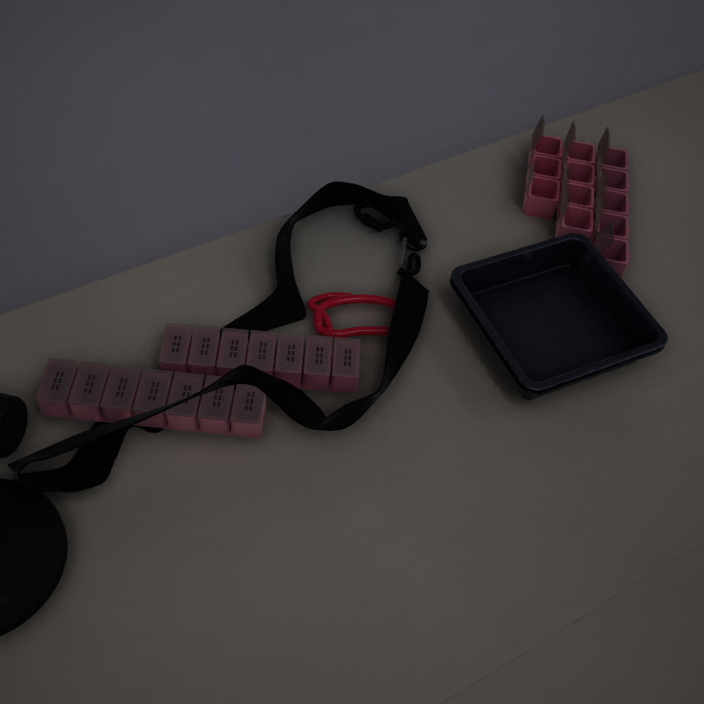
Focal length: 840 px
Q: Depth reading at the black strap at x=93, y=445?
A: 20.6 in
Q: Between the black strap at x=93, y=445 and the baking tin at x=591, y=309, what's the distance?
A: 14.1 in
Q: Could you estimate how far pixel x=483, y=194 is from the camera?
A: 27.2 in
